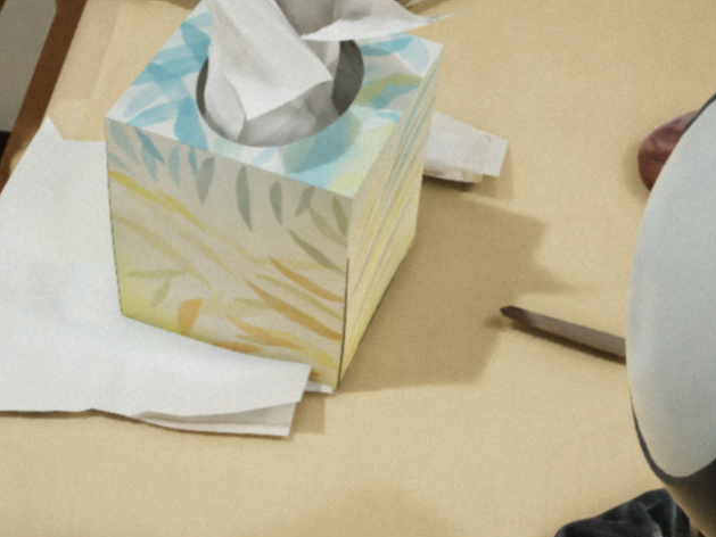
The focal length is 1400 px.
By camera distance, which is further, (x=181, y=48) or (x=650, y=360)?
(x=181, y=48)

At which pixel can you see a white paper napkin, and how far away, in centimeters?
[41,263], 69.7 centimeters

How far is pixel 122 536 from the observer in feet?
1.959

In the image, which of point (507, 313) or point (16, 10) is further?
point (16, 10)

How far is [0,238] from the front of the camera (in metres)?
0.709

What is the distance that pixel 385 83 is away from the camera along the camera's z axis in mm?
609

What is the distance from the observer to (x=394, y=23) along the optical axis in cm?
56.8

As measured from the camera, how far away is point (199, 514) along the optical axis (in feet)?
1.990

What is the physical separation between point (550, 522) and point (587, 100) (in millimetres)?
292

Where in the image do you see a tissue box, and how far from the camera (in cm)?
(337, 166), 57.2 cm

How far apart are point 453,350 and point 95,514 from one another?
18.8cm

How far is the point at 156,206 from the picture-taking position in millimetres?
616

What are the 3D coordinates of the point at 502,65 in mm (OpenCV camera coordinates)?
(86, -121, 830)

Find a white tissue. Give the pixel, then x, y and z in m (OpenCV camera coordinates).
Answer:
(248, 72), at (-0.043, -0.078, 0.553)

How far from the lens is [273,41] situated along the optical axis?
55.1 cm

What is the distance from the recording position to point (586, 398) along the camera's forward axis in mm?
662

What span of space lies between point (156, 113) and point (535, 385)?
0.222 meters

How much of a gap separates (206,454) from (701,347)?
1.430 ft

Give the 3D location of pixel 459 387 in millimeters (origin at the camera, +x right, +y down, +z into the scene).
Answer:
(48, 56, 662)
